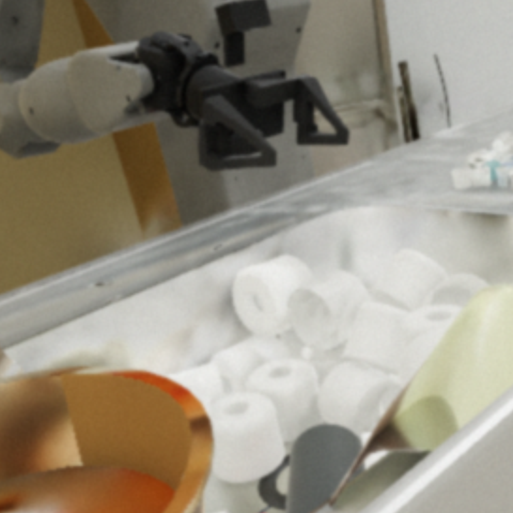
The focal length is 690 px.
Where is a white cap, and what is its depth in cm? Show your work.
Position in the image: (337, 299)
Edge pixels: (293, 330), (366, 291)
Span in the image = sqrt((366 - 293)**2 + (330 - 291)**2) = 83 px
True span ~ 7.4 cm
Depth = focal length * true span / span in the image = 690 * 7.4 / 83 = 61.5 cm
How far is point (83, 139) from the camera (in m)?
0.913
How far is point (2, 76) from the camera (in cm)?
98.8
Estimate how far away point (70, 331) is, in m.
0.533
